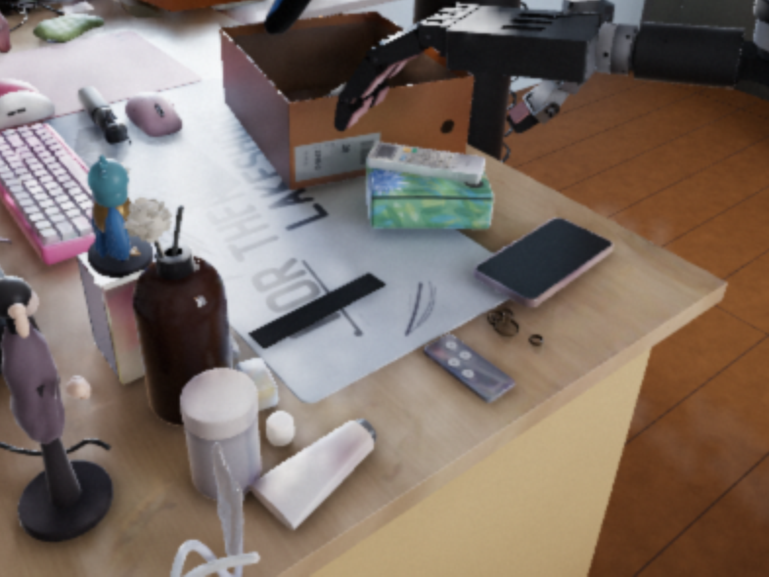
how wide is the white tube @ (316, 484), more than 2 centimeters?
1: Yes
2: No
1

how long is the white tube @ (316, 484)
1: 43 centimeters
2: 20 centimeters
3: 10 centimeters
3

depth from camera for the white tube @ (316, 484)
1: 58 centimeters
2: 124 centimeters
1

